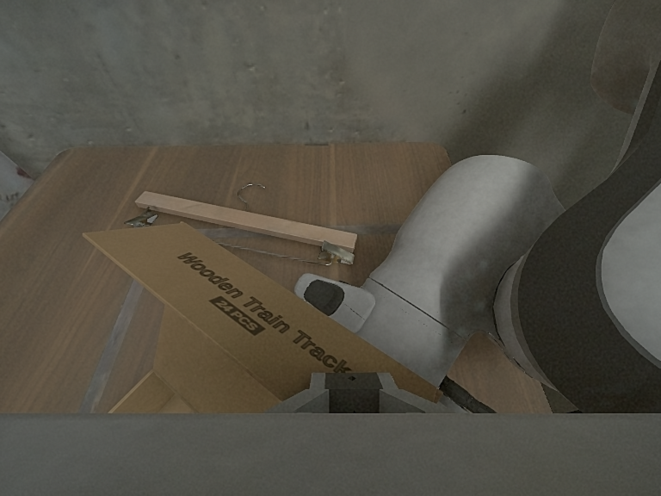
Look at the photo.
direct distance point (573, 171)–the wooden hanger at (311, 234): 622 millimeters
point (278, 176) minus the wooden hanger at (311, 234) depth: 101 millimeters
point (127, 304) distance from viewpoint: 381 millimeters
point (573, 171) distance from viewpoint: 655 millimeters
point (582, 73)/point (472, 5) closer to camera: point (472, 5)
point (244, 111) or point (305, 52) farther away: point (244, 111)
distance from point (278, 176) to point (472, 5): 378 millimeters
